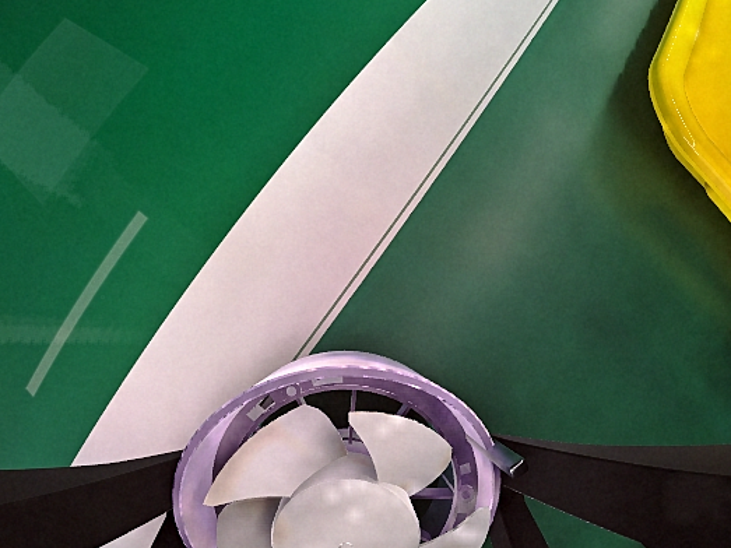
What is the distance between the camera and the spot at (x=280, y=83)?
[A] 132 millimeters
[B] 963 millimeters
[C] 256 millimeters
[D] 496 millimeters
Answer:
[A]
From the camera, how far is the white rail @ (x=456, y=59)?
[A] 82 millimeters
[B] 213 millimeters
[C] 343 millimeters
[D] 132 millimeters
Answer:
[D]
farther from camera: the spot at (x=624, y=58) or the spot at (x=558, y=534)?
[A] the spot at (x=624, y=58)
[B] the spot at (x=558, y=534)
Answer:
[A]
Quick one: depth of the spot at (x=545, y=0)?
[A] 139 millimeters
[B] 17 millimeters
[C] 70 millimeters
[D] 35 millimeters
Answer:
[A]
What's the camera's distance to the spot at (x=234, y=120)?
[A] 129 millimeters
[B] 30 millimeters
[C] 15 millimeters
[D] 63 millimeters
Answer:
[A]
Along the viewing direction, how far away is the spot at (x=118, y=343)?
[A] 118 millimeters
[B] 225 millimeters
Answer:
[A]
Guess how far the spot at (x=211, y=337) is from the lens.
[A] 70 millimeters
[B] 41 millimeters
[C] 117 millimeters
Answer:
[C]
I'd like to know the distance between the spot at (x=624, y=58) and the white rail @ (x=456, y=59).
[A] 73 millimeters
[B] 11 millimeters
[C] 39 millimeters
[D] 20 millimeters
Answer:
[A]
